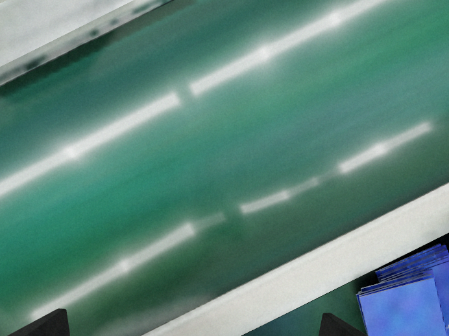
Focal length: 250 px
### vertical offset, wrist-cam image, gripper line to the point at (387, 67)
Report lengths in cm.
To bring the jaws onto the point at (387, 67) vertically in the wrist view, the gripper should travel 12 centimetres up.

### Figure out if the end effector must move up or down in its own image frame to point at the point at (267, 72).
To be aimed dead at the point at (267, 72), I should move in my camera view up.

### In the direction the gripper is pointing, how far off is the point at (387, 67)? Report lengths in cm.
The forward distance from the fingertips along the gripper's axis to the point at (387, 67) is 15 centimetres.

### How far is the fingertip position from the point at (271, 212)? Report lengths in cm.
The point at (271, 212) sits 14 centimetres from the gripper's fingertips.

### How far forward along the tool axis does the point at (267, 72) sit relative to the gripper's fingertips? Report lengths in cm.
The fingertips would draw level with the point at (267, 72) after a forward move of 15 centimetres.

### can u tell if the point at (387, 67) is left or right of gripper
The point at (387, 67) is positioned to the gripper's right.

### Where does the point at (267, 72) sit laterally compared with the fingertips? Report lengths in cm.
Compared with the fingertips, the point at (267, 72) sits off to the side by 6 centimetres to the right.

